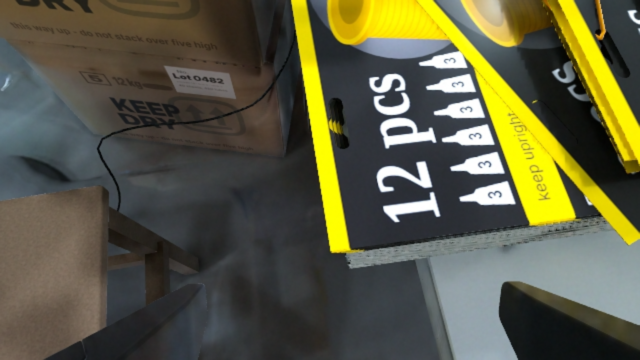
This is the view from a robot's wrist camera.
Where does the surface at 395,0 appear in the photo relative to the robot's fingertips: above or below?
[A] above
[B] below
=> A
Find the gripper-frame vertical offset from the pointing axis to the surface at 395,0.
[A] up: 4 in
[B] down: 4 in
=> A
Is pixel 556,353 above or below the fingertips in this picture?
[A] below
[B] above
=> A
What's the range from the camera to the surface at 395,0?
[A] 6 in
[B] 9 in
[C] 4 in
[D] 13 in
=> B
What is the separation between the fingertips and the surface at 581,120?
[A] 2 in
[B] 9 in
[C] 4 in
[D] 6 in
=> D
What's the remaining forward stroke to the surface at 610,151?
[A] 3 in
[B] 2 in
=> A
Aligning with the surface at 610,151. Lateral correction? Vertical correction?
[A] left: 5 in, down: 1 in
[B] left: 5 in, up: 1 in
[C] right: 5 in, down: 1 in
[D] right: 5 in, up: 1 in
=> D
